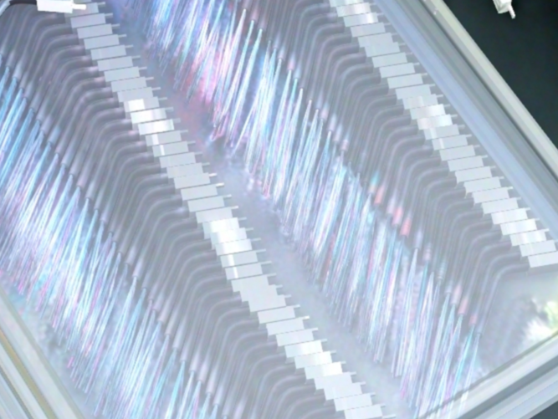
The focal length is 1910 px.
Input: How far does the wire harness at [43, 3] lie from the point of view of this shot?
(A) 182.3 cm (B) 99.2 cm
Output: B
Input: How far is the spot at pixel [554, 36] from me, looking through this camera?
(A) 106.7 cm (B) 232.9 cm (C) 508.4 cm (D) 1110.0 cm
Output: A
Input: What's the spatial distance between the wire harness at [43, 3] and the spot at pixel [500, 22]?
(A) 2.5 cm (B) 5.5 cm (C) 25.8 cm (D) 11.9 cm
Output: C
